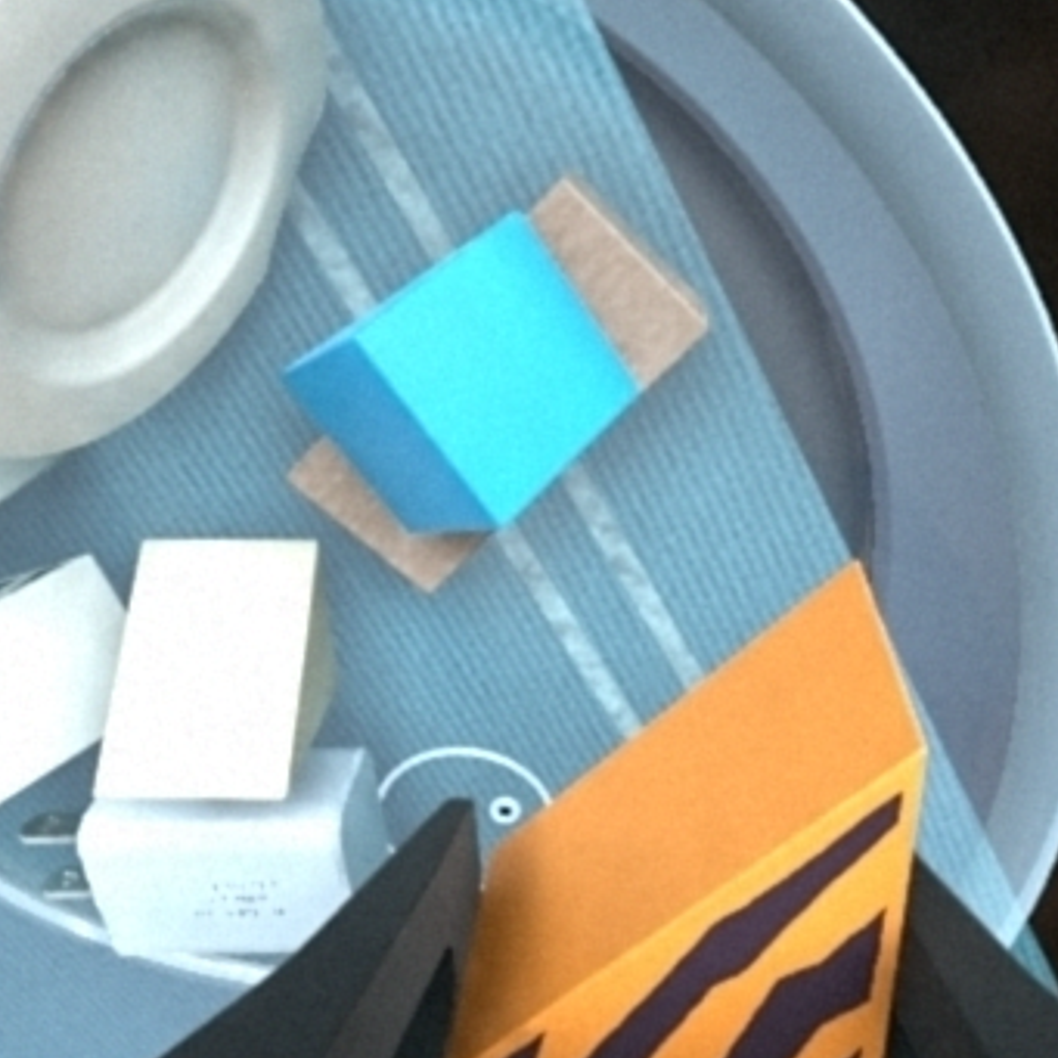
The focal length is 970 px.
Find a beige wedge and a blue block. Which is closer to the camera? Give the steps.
Beige wedge: pixel (200, 718), depth ≈ 14.8 cm
Blue block: pixel (414, 401), depth ≈ 11.2 cm
Compare the depths: 11.2 < 14.8
Closer to the camera: blue block
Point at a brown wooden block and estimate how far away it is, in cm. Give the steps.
Pixel: (659, 327)
Edge pixels: (537, 201), (679, 356)
Apparent size = sqrt((679 - 537)^2 + (356 - 201)^2) = 210 px
Physical size ≈ 2.7 cm
Distance from the camera = focal length * physical size / apparent size = 970 * 2.7 / 210 = 12.5 cm
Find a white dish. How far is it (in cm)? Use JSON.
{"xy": [20, 162], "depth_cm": 9.2}
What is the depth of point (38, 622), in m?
0.155
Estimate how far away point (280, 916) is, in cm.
16.1
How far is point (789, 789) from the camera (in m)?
0.081
